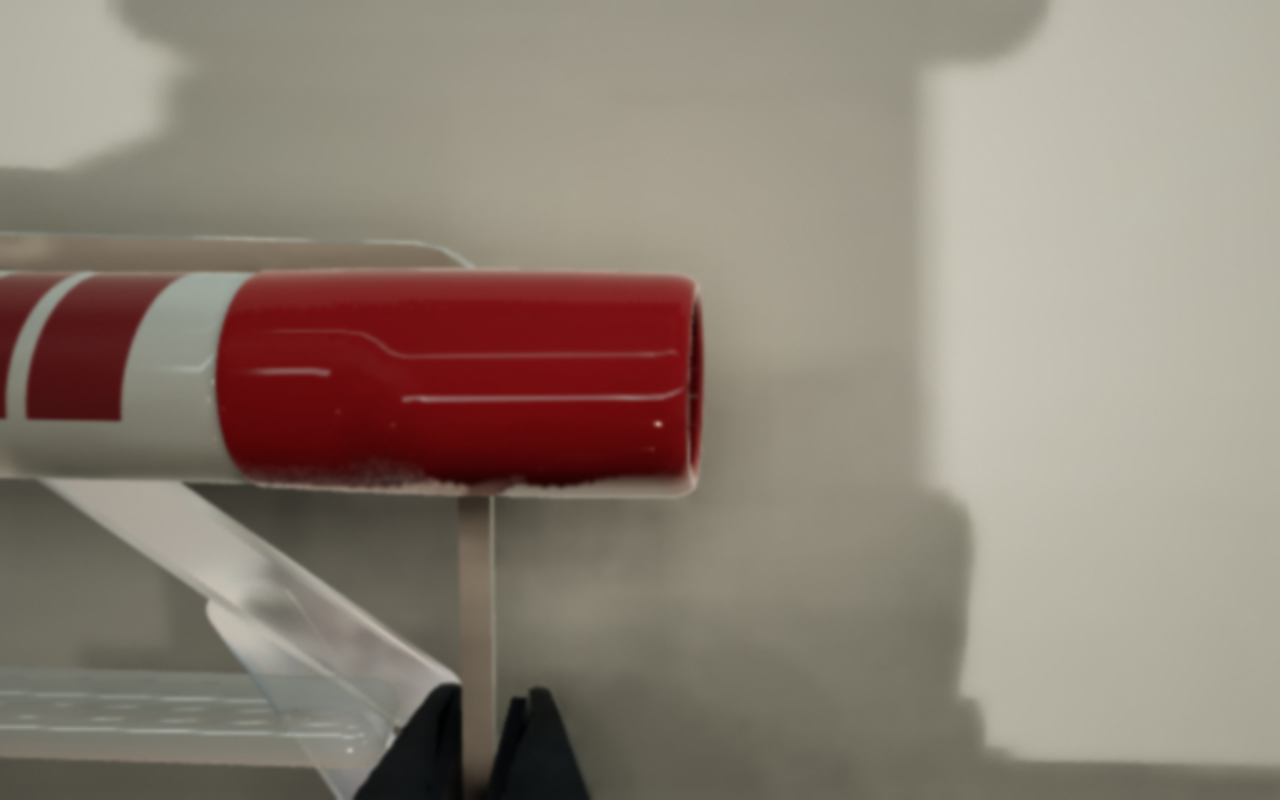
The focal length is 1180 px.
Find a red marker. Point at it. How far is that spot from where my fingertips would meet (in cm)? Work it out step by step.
Where the fingertips would meet: at (494, 750), depth ≈ 10.8 cm
Red marker: at (373, 355), depth ≈ 7.4 cm
Forward = object depth − fingertip depth = 7.4 − 10.8 = -3.4 cm
Right of the fingertips ≈ -0.3 cm
Down from the fingertips ≈ -3.5 cm
Distance = √(forward² + right² + down²) = √((-3.4)² + (-0.3)² + (-3.5)²) = 4.9 cm
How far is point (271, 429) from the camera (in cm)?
7.5
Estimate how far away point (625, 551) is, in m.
0.117
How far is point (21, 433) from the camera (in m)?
0.078
